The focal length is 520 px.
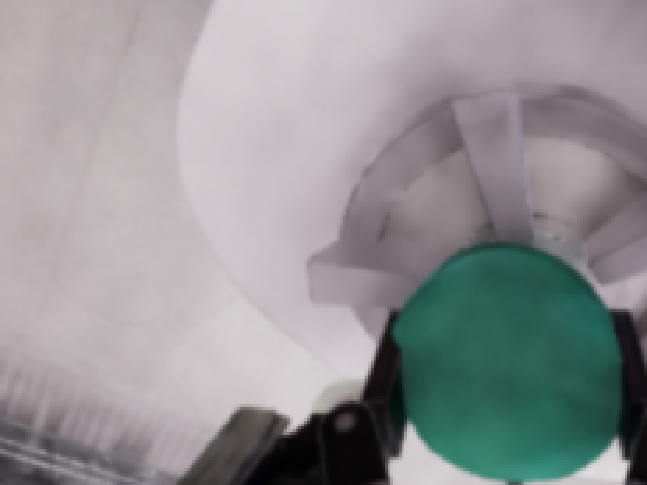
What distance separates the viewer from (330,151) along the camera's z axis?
0.179 m

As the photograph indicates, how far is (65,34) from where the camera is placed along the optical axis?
0.698 meters

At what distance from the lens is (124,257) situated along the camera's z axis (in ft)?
2.835

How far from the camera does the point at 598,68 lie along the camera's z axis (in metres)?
0.134

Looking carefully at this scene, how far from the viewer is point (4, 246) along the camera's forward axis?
912 mm

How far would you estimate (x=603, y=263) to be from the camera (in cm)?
14.0

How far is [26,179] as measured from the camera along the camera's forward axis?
2.731 feet

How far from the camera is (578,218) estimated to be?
0.150 m

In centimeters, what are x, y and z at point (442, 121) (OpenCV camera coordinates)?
(3.7, -3.6, 14.8)

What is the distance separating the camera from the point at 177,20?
25.39 inches

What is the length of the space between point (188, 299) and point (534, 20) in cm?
78.8

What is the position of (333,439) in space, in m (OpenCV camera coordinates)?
(0.005, 0.041, 0.117)

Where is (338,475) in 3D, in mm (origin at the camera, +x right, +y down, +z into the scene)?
(6, 46, 109)
